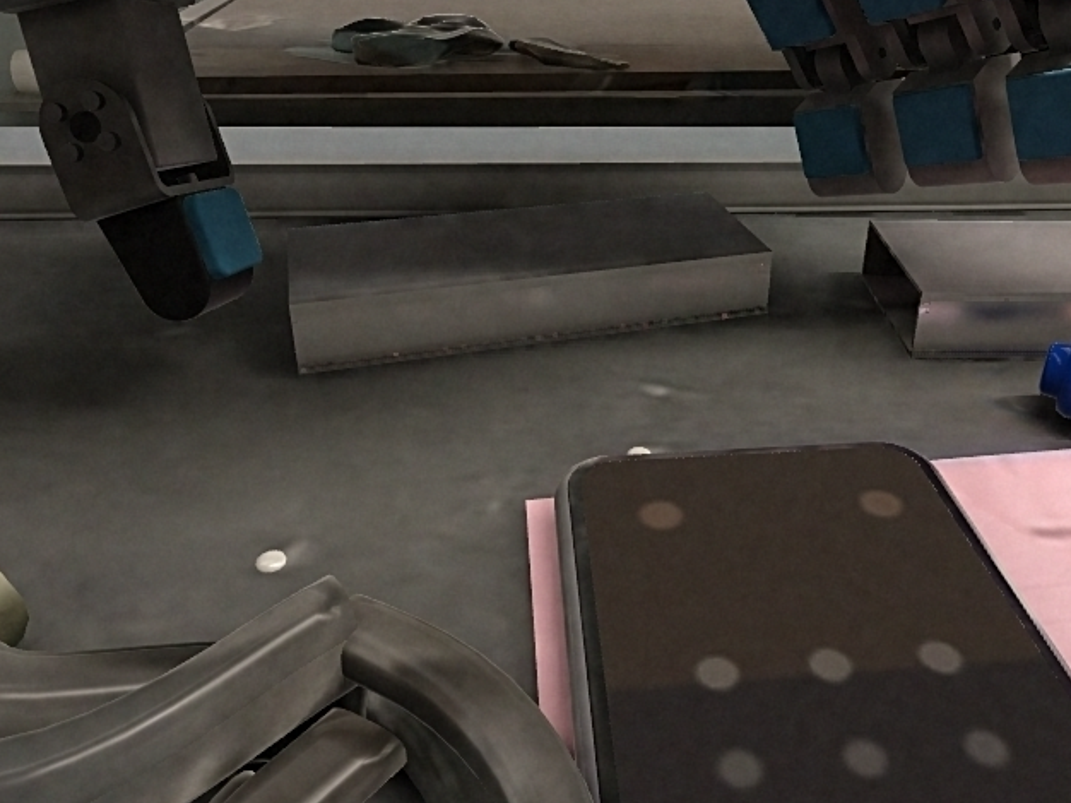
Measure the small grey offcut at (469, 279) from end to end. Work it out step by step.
Real size ≈ 12.3 cm
Edge pixels: (289, 302), (763, 243)
Size in the image = √((763 - 289)² + (302 - 243)²) = 478 px
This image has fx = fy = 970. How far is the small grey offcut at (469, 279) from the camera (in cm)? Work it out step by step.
Depth = focal length × real size / size in the image = 970 × 12.3 / 478 = 25.0 cm
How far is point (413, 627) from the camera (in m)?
0.13
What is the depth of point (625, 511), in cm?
17.1
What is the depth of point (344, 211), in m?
0.32
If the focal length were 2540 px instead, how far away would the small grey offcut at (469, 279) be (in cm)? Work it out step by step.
Depth = focal length × real size / size in the image = 2540 × 12.3 / 478 = 65.4 cm
